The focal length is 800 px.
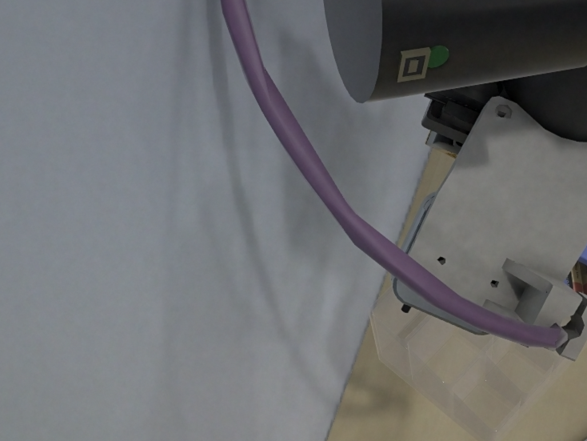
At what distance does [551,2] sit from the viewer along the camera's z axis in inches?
7.28

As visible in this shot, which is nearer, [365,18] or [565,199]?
[365,18]

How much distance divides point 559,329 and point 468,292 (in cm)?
4.0

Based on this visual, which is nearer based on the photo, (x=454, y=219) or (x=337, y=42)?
(x=337, y=42)

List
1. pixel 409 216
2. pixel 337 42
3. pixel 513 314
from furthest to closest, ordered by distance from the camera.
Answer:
pixel 409 216 > pixel 513 314 > pixel 337 42

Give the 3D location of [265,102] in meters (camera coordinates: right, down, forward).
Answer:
(-0.007, -0.030, 0.203)

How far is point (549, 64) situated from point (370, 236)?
0.198 ft

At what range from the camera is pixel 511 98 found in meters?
0.286

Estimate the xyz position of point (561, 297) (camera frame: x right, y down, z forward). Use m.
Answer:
(0.084, 0.024, 0.253)

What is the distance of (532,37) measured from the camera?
0.190 metres

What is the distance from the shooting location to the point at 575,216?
0.273 meters

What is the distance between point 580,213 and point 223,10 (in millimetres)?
142

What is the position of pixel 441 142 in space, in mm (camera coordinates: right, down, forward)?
(58, -31, 321)

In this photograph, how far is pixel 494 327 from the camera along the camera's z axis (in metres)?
0.221

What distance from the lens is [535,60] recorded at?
0.198 metres

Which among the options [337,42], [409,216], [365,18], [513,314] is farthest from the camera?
[409,216]

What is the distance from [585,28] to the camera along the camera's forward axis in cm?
19.2

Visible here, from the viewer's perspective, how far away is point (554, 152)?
10.96 inches

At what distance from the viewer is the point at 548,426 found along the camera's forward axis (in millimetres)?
453

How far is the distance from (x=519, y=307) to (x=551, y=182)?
0.143 feet

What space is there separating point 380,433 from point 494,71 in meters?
0.314

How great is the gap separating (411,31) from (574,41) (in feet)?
0.139
